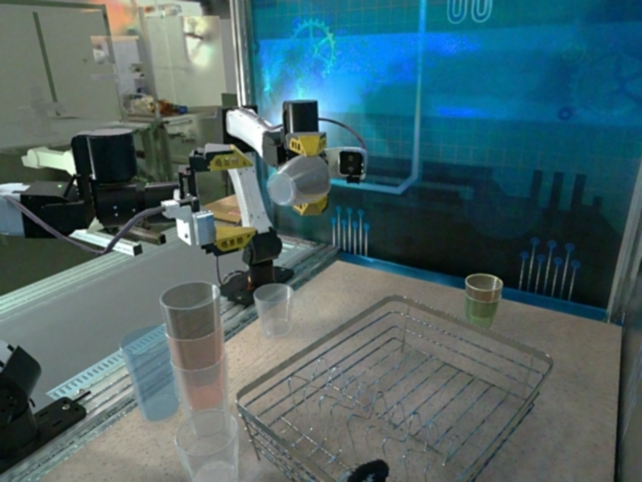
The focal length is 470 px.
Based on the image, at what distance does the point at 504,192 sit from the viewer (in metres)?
1.110

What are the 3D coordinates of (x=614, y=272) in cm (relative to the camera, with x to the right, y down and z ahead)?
(65.3, 7.0, 104.1)

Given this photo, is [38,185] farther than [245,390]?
No

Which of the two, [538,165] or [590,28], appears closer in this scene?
[590,28]

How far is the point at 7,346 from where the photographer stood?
688mm

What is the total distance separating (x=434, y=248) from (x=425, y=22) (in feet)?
1.828

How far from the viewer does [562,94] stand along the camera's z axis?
0.980 metres

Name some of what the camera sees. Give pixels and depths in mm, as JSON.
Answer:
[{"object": "clear cup", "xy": [189, 311], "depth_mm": 634}, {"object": "colourless cup", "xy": [314, 185], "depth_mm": 678}, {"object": "silver wire dish rack", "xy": [255, 418], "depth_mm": 618}]

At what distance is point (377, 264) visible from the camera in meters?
1.371

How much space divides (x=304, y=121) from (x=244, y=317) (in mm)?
504

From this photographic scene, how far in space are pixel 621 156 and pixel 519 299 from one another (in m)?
0.404

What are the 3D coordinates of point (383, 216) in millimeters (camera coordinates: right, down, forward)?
(174, -69, 1306)

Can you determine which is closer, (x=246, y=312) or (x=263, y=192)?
(x=246, y=312)

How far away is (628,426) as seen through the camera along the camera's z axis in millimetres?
679

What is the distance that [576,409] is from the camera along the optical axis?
77.4 centimetres

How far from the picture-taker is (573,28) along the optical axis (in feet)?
3.061

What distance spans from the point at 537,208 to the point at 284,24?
0.813 metres

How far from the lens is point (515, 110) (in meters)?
1.038
